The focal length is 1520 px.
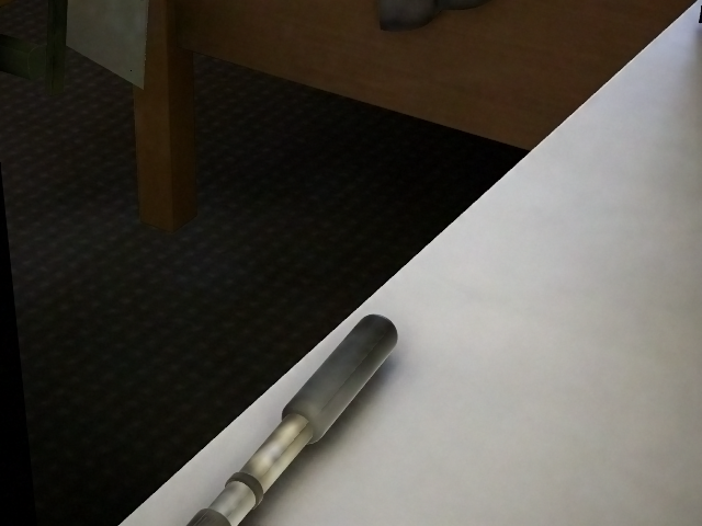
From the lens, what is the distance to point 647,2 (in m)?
1.55

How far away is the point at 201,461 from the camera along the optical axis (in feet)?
1.49

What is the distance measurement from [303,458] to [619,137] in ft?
0.82

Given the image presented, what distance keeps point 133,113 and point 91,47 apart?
1.495 feet

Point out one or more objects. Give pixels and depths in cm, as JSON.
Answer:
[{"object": "pen", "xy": [273, 448], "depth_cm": 44.1}]

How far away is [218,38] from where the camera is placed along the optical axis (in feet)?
6.13

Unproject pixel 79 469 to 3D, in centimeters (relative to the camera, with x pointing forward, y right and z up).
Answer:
(162.0, -28.9, -22.0)

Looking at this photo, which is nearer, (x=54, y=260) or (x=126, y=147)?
(x=54, y=260)

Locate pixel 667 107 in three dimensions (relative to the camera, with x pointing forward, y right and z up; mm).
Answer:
(668, 139, 68)

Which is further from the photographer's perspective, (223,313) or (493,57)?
(223,313)

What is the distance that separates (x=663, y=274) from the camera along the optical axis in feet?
1.81

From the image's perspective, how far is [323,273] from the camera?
6.444 feet

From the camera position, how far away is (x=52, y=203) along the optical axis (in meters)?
2.10

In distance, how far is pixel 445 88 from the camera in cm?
172.5

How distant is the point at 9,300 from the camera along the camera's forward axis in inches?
41.10

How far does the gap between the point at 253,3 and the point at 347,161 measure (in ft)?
1.49

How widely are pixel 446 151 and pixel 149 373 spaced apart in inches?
26.95

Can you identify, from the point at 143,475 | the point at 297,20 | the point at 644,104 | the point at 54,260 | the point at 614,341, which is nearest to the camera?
the point at 614,341
